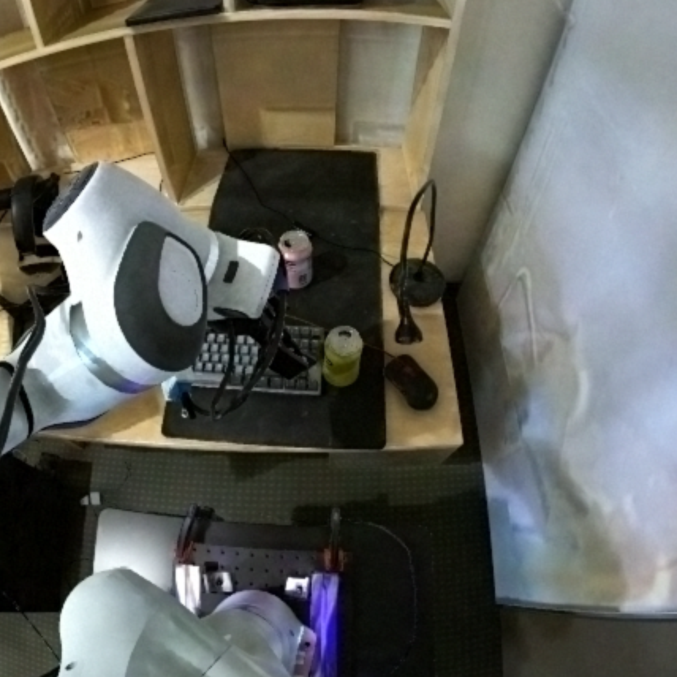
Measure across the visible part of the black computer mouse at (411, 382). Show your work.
Actual span: about 11.7 cm
Opposite edges: (392, 359), (433, 408)
Apparent span = sqrt((433 - 392)^2 + (408 - 359)^2) = 64 px
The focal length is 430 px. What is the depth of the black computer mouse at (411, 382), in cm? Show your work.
Distance = focal length * actual span / apparent span = 430 * 11.7 / 64 = 78.6 cm
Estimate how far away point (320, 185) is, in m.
1.02
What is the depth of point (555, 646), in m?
0.81
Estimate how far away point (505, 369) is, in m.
1.32
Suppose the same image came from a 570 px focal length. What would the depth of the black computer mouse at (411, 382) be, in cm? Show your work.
Distance = focal length * actual span / apparent span = 570 * 11.7 / 64 = 104.2 cm
